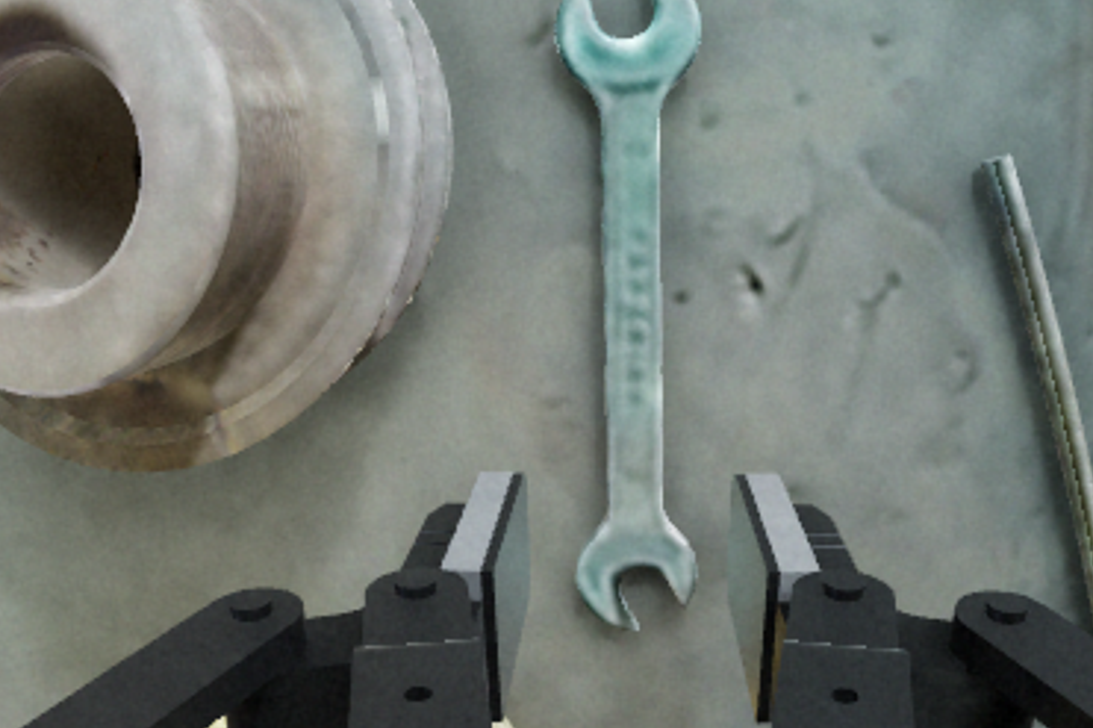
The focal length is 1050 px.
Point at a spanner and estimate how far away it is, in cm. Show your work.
Location: (634, 322)
Edge pixels: (627, 39), (627, 630)
Size in pixels = 630 − 39 = 591 px
Physical size ≈ 10.7 cm
Depth = focal length × physical size / size in pixels = 1050 × 10.7 / 591 = 19.0 cm
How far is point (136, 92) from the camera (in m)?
0.102
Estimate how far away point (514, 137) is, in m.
0.171
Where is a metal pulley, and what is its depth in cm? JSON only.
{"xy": [231, 119], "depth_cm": 10.4}
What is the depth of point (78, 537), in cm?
19.3
